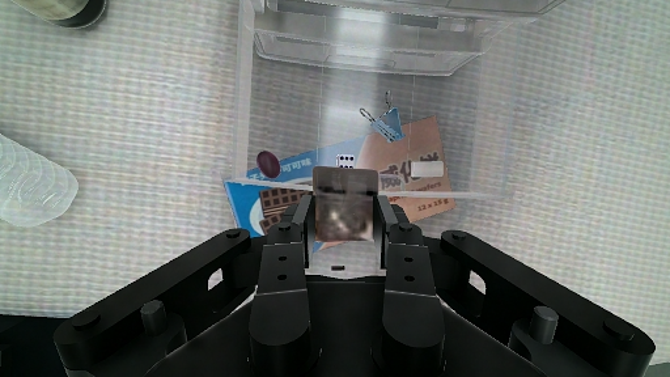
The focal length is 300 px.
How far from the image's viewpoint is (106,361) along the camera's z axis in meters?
0.067

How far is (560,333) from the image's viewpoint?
71 millimetres

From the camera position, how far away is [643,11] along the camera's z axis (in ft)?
1.120

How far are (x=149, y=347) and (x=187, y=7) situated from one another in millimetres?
334

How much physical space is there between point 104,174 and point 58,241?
84 millimetres

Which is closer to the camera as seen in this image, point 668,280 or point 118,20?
point 118,20

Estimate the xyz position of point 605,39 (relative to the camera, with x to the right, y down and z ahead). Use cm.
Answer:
(31.1, -17.1, 34.0)

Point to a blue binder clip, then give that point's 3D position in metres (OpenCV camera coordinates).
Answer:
[393,134], at (0.045, -0.042, 0.229)

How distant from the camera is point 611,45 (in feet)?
1.120

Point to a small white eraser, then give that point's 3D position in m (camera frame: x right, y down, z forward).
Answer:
[433, 170], at (0.084, -0.015, 0.252)

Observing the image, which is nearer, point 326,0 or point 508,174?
point 326,0

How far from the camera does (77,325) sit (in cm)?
6.6

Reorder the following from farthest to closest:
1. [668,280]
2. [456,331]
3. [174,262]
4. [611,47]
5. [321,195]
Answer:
1. [668,280]
2. [611,47]
3. [321,195]
4. [174,262]
5. [456,331]

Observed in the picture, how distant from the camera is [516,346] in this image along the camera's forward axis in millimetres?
74

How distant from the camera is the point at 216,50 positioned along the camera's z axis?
0.998 ft

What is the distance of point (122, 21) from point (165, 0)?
4.7cm

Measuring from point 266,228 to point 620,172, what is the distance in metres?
0.419

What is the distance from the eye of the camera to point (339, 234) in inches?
6.14

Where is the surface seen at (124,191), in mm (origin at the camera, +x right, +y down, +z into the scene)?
(-218, 3, 307)
